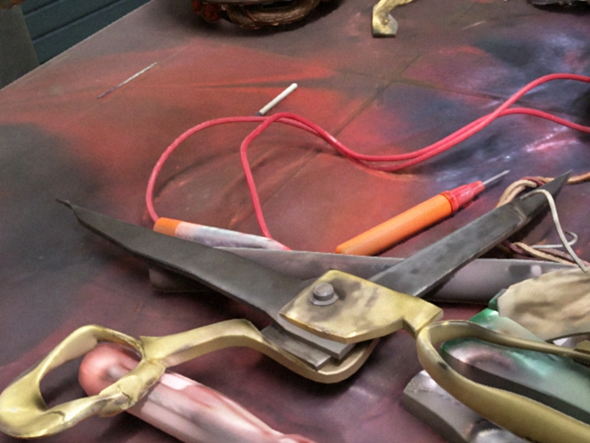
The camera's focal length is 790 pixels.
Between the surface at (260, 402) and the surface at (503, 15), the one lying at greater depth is the surface at (503, 15).
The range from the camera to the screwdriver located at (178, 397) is 25 centimetres.
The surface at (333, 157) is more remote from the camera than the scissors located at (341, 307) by 13 centimetres.
